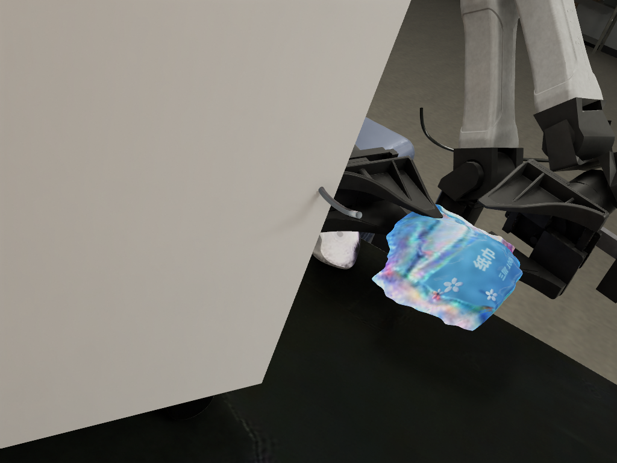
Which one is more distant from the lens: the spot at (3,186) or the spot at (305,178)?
the spot at (305,178)

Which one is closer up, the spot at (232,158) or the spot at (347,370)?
the spot at (232,158)

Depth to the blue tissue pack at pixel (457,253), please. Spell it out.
sixty-six centimetres

